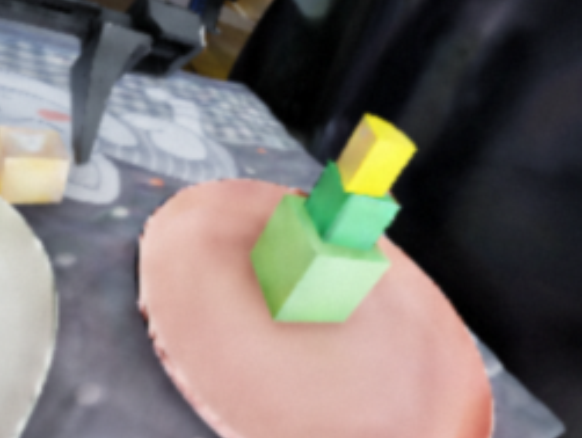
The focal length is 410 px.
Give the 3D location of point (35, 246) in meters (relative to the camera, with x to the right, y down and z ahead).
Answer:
(-0.101, 0.010, 0.161)

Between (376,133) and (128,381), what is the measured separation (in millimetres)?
145

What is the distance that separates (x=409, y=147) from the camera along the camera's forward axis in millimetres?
188

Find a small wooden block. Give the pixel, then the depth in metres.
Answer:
(15, 149), 0.195 metres

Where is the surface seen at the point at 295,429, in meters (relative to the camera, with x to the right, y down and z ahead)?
(0.002, 0.088, 0.178)

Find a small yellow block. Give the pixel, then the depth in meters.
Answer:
(374, 151), 0.180 meters

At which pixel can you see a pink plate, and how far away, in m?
(297,385), 0.197 m

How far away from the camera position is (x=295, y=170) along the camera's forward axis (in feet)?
1.284

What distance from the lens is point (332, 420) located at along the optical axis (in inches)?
7.50

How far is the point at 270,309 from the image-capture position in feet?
0.737

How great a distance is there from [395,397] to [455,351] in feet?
0.182

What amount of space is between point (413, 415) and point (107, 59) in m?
0.246

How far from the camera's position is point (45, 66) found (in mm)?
339

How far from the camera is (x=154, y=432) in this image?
0.155 m

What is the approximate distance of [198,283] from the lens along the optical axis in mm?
218

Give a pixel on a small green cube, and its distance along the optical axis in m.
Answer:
[372,214], 0.203 m

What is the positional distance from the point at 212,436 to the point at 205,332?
46 mm

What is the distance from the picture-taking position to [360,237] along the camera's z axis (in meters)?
0.212

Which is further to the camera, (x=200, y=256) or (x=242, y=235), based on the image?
(x=242, y=235)
